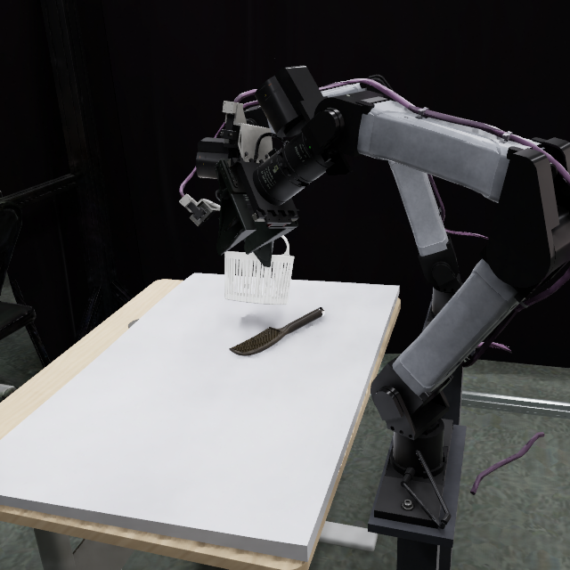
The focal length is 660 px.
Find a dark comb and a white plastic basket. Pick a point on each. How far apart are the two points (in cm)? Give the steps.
Dark comb: at (267, 336), depth ~ 122.5 cm
White plastic basket: at (282, 278), depth ~ 123.9 cm
Difference across the image ~ 11.2 cm
Depth difference = 123.9 - 122.5 = 1.4 cm
Straight-line distance = sqrt(difference across the image**2 + depth difference**2) = sqrt(11.2**2 + 1.4**2) = 11.3 cm
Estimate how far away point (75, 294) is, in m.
2.586
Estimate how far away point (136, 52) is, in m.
2.275
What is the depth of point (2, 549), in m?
1.636
